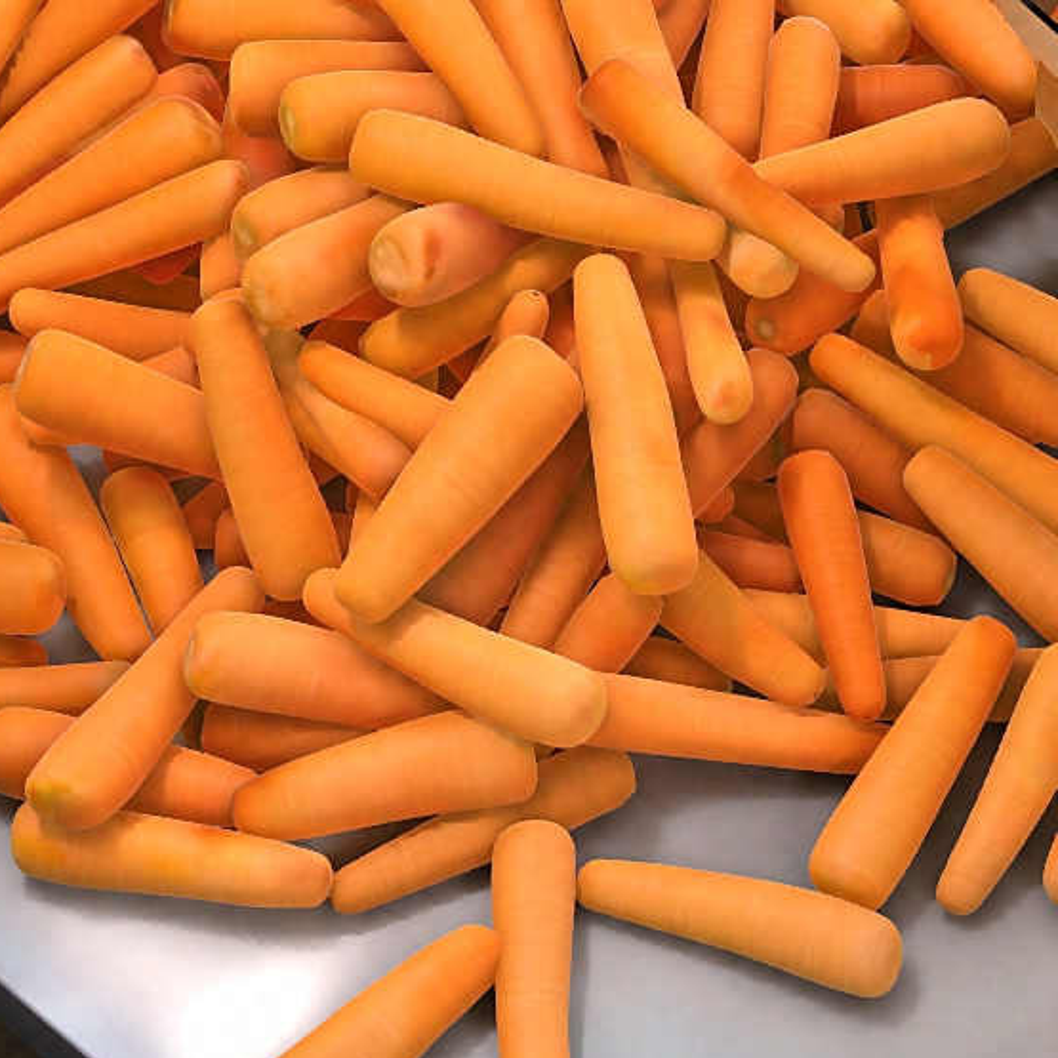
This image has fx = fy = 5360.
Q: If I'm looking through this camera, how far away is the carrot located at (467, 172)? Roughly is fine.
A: ~2.7 m
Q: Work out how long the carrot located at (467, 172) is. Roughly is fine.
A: ~0.2 m
